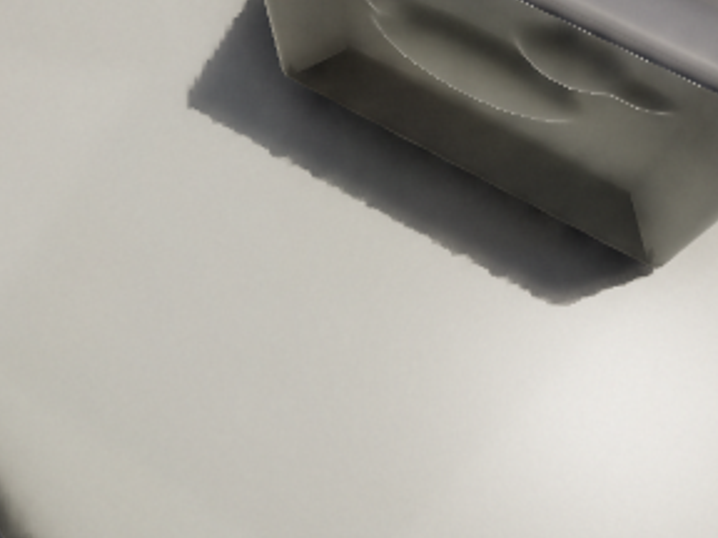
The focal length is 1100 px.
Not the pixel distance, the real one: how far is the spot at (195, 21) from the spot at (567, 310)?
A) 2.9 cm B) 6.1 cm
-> B
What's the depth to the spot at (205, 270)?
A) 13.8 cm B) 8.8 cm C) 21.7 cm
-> A
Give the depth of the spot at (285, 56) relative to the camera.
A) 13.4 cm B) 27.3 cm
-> A
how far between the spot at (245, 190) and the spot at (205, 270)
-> 1.1 cm
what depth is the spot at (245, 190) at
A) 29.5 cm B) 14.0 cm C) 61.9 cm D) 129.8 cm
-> B
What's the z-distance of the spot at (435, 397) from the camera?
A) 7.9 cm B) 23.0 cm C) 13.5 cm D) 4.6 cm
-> C
